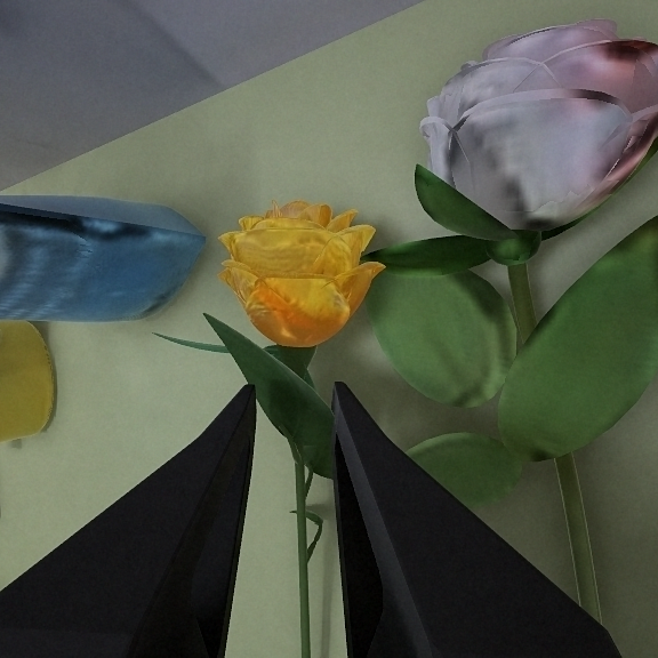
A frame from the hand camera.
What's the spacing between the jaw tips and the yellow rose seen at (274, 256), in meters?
0.043
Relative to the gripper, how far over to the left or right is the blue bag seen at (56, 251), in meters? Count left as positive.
0.086
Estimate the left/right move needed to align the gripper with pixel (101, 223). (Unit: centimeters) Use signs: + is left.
7.1
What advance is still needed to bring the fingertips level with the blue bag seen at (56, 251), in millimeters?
39
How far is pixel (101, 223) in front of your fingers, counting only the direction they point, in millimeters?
47
